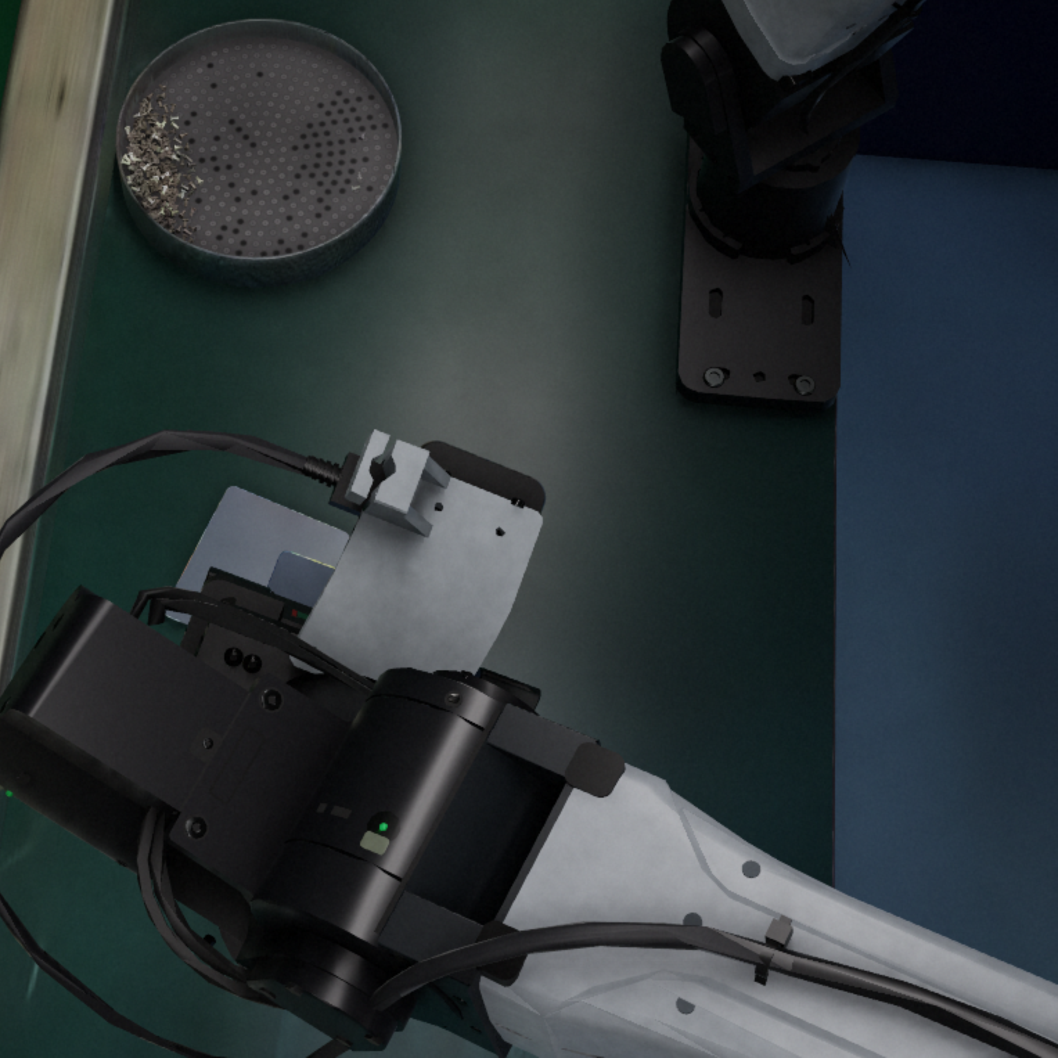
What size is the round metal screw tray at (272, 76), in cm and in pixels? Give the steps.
Physical size ≈ 13.0 cm
Opposite edges: (116, 153), (401, 153)
Size in pixels = 401 − 116 = 285 px
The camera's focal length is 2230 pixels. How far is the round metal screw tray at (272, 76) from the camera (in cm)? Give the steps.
Depth = focal length × physical size / size in pixels = 2230 × 13.0 / 285 = 101.7 cm
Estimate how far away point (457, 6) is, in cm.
106.4
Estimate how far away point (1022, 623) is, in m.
1.814
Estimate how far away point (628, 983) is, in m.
0.483
